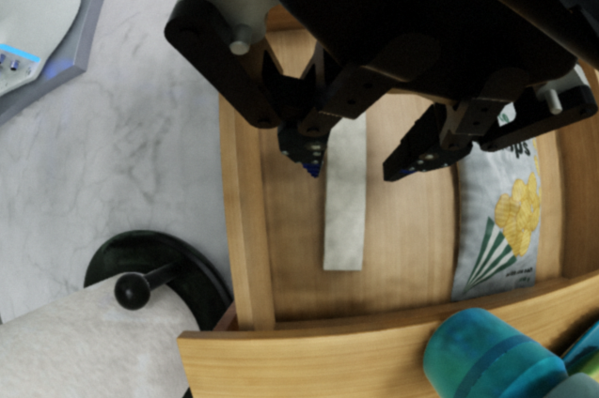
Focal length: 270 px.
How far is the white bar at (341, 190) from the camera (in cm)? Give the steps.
Real span ≈ 3.0 cm
Opposite edges: (325, 190), (365, 191)
Span in pixels = √((365 − 325)² + (191 − 190)²) = 40 px
Distance from the camera = focal length × real span / span in pixels = 270 × 3.0 / 40 = 20.2 cm
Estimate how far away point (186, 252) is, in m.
0.24
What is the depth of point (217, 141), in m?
0.24
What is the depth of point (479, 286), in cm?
20.1
